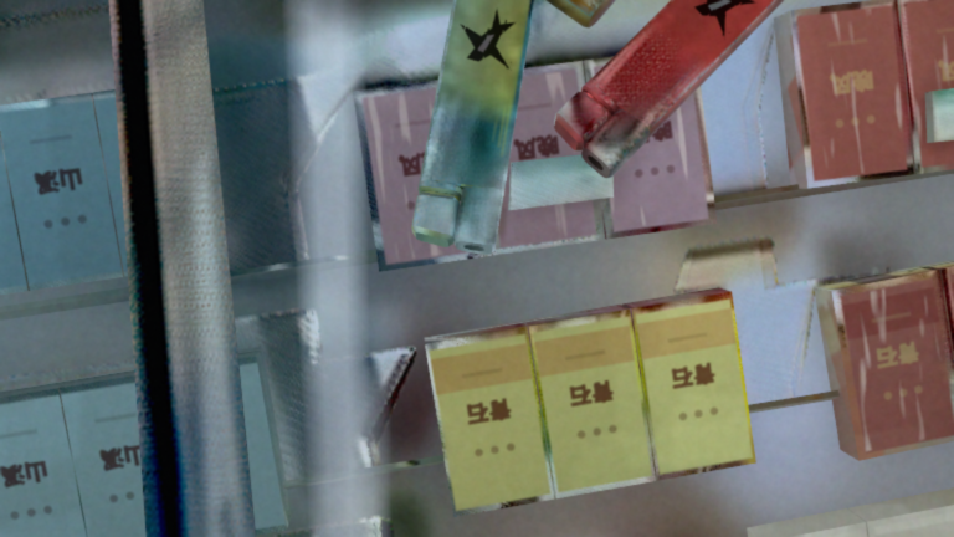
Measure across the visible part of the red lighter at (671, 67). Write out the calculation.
Physical size ≈ 2.3 cm
Endpoints: (637, 33), (695, 91)
Size in pixels = √((695 − 637)² + (91 − 33)²) = 82 px
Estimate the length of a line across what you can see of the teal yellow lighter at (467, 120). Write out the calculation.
Physical size ≈ 2.3 cm
Endpoints: (432, 115), (514, 128)
Size in pixels = √((514 − 432)² + (128 − 115)²) = 83 px
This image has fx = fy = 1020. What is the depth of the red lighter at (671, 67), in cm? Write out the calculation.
Distance from the camera = focal length × physical size / size in pixels = 1020 × 2.3 / 82 = 28.6 cm
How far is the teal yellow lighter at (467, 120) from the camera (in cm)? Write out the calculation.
Distance from the camera = focal length × physical size / size in pixels = 1020 × 2.3 / 83 = 28.3 cm
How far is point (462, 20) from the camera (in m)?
0.290
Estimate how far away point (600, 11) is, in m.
0.295
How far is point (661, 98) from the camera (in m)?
0.283
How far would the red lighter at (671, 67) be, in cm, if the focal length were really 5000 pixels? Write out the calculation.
Distance from the camera = focal length × physical size / size in pixels = 5000 × 2.3 / 82 = 140.2 cm
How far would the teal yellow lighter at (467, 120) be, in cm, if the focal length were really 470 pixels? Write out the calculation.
Distance from the camera = focal length × physical size / size in pixels = 470 × 2.3 / 83 = 13.0 cm
